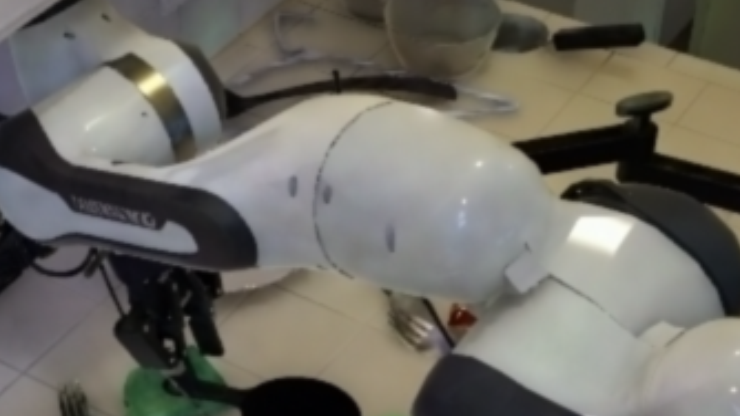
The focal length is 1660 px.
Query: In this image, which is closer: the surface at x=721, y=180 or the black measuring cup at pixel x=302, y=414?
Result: the surface at x=721, y=180
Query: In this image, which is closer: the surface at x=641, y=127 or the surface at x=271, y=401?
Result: the surface at x=641, y=127
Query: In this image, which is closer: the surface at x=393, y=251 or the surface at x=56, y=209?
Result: the surface at x=393, y=251
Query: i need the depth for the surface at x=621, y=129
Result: 1.2 meters
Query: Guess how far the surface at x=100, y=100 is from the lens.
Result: 1.1 meters
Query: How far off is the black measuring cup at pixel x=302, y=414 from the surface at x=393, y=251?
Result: 0.5 meters
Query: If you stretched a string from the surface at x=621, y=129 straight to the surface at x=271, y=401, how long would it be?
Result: 0.4 meters
